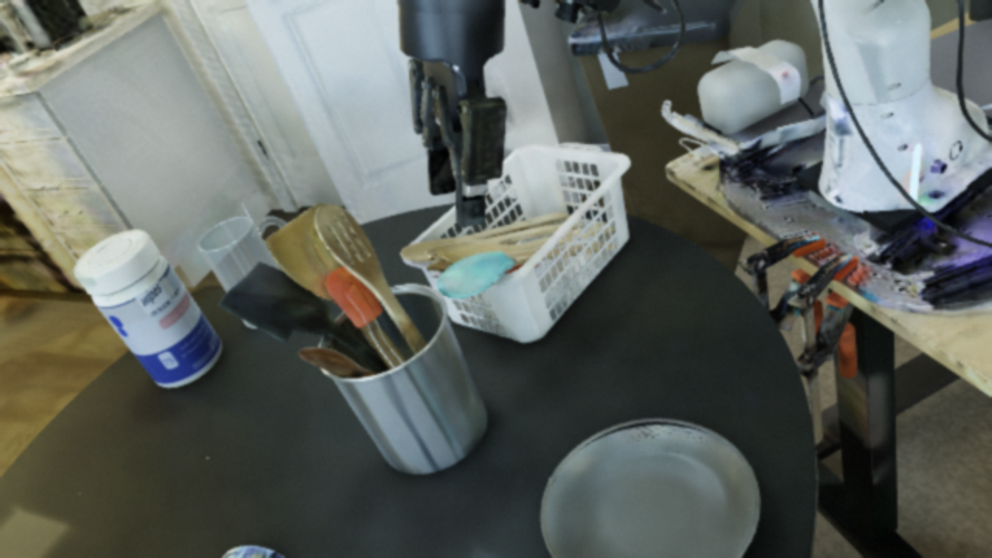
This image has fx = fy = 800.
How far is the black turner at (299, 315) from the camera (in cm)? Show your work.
Physical span ≈ 17.6 cm
Edge pixels: (238, 282), (382, 360)
Span in pixels = √((382 - 238)² + (360 - 282)²) = 164 px
Distance = focal length · physical span / span in pixels = 800 · 17.6 / 164 = 85.9 cm
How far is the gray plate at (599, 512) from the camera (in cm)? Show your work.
Physical span ≈ 19.8 cm
Edge pixels: (545, 488), (757, 488)
Span in pixels = 757 - 545 = 212 px
Distance = focal length · physical span / span in pixels = 800 · 19.8 / 212 = 74.7 cm
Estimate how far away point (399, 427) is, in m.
0.835
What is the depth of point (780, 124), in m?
1.248
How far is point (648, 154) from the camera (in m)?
2.141
